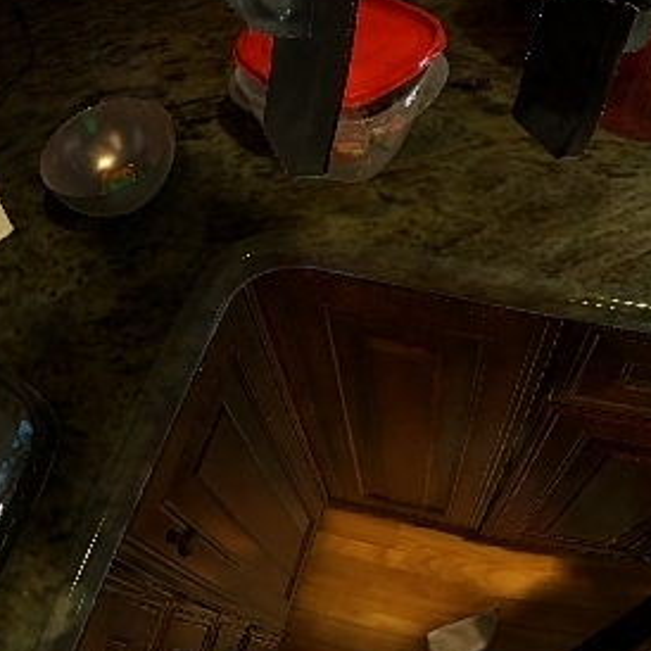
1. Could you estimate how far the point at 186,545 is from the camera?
The depth is 51.4 centimetres.
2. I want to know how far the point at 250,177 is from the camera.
Close to 54.5 centimetres.
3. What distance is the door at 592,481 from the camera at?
Close to 76.9 centimetres.
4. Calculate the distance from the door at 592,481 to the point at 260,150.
Looks like 58.5 centimetres.
